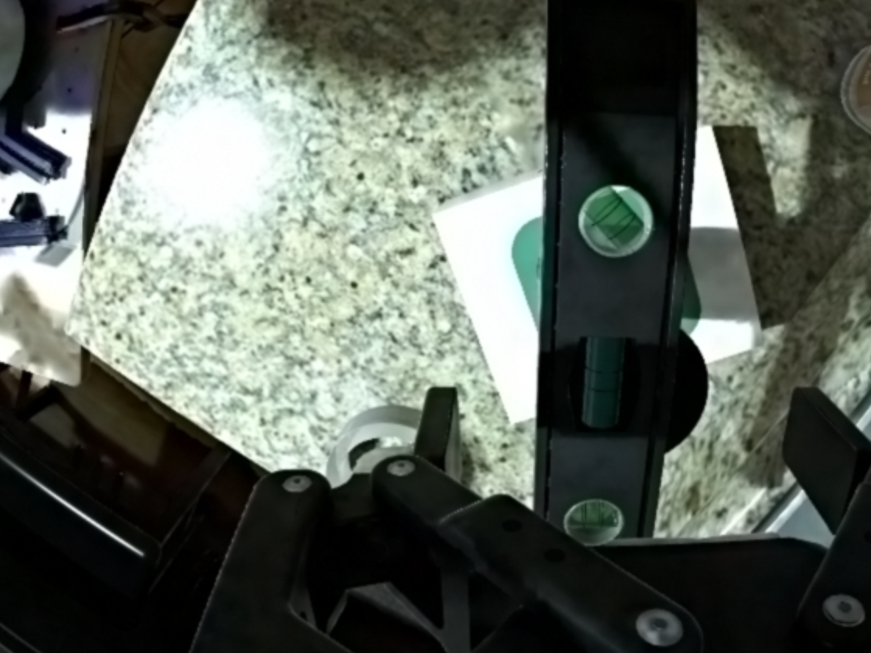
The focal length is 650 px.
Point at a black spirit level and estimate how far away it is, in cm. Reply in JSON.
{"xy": [612, 139], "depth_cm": 15.3}
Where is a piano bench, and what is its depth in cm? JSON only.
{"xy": [28, 518], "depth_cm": 102.0}
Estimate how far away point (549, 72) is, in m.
0.148
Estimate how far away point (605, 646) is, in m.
0.070
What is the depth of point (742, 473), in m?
0.369
